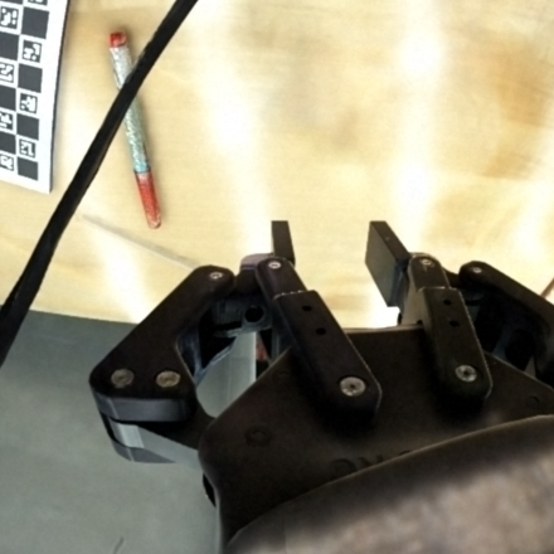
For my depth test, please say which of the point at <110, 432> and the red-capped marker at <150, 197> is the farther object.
the red-capped marker at <150, 197>

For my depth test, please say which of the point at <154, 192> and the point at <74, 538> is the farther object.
the point at <74, 538>

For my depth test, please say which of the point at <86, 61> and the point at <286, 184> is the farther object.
the point at <286, 184>

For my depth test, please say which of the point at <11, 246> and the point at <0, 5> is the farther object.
the point at <11, 246>

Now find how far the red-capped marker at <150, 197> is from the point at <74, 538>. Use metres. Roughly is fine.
approx. 0.45 metres

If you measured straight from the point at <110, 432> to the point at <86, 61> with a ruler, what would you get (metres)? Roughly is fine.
approx. 0.22 metres

